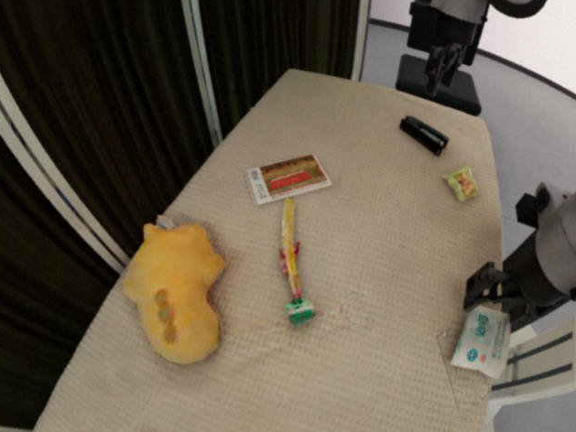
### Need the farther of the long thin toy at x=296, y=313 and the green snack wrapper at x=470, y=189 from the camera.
That's the green snack wrapper.

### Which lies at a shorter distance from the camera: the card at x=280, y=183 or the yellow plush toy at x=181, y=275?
Should be the yellow plush toy.

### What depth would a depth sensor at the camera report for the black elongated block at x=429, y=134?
I'd estimate 591 millimetres.

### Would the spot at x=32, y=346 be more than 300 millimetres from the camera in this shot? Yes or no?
yes

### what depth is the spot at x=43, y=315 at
Approximately 489 millimetres.

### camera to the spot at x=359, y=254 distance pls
446 millimetres.

